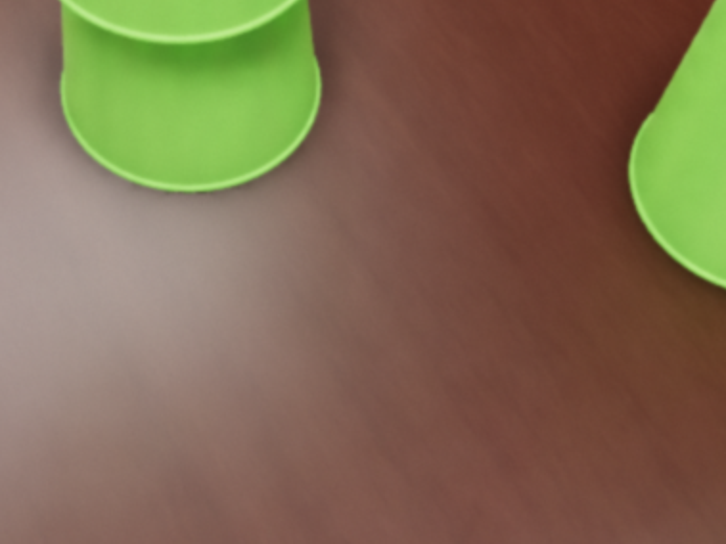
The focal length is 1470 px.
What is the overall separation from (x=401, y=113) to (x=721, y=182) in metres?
0.08

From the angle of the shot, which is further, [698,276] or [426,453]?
[698,276]

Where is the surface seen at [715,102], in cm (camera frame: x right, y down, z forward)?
(7.1, -3.4, 29.6)

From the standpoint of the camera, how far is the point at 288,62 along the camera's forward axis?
0.32 meters

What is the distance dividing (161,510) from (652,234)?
12.5 centimetres

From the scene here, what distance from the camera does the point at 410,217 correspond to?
33.1cm

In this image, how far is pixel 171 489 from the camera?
29.4cm

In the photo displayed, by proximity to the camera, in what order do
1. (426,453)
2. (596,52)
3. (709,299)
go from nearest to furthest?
(426,453) < (709,299) < (596,52)

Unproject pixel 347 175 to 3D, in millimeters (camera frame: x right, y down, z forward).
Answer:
(-3, -22, 336)

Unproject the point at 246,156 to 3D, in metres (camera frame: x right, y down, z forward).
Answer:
(-0.026, -0.026, 0.326)

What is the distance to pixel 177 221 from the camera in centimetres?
32.7

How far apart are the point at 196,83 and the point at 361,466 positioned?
8.5 centimetres

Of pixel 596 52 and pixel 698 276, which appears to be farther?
pixel 596 52

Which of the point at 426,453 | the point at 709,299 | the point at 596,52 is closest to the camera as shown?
the point at 426,453

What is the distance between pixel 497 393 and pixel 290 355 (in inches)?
1.75

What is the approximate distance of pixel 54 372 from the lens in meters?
0.31

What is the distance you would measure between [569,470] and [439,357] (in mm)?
37

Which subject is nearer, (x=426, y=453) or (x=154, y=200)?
(x=426, y=453)

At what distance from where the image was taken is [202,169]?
0.33m

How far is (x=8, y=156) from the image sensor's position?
1.094 feet

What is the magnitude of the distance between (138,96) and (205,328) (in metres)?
0.05

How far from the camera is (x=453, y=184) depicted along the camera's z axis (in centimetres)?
33.6

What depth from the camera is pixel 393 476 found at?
0.30 metres
